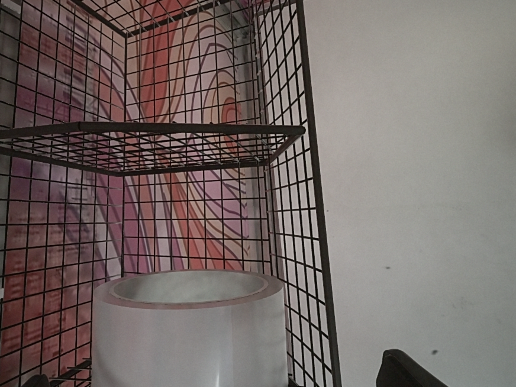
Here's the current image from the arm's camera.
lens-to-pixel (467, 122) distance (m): 0.375
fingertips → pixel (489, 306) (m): 0.391
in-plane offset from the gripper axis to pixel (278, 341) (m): 0.029 to the right, then 0.036 down
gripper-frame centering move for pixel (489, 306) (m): 0.291 to the right, then 0.172 down
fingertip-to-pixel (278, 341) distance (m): 0.064
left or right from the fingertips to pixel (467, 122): right
